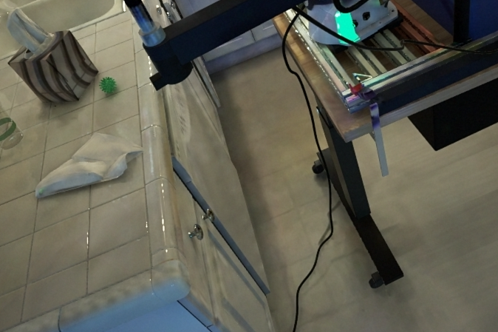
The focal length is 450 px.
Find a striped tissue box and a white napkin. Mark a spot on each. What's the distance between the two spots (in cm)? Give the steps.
Striped tissue box: pixel (57, 80), depth ≈ 106.9 cm
White napkin: pixel (113, 151), depth ≈ 95.2 cm
Gap in the image plane ≈ 24.2 cm
Depth gap = 106.9 − 95.2 = 11.7 cm
Total distance = √(gap in the image plane² + depth gap²) = √(24.2² + 11.7²) = 26.9 cm
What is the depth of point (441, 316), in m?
1.454
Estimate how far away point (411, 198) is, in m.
1.766
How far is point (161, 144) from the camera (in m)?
0.945
